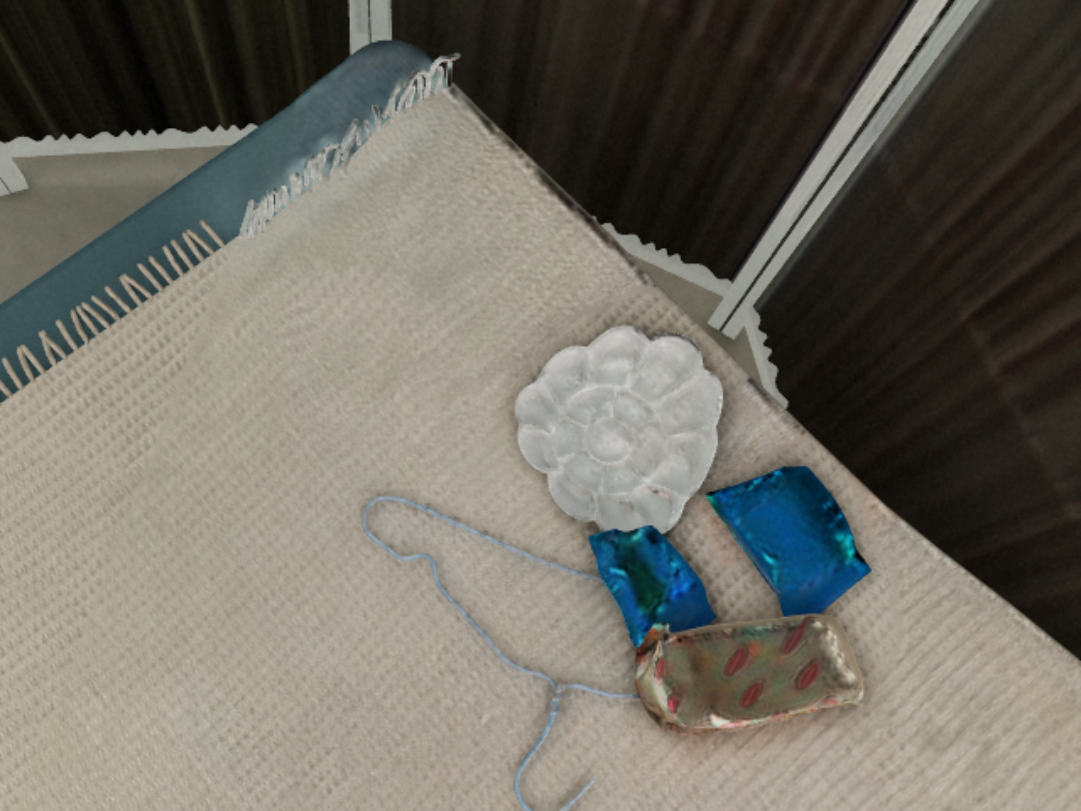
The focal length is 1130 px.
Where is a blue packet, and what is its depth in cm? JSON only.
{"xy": [825, 553], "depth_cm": 90.9}
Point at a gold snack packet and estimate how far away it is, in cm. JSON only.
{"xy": [725, 691], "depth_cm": 85.7}
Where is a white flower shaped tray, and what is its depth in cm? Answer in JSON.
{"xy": [607, 433], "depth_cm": 95.1}
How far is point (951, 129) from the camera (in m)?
1.055
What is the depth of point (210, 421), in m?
0.950
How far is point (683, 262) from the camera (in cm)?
165.5
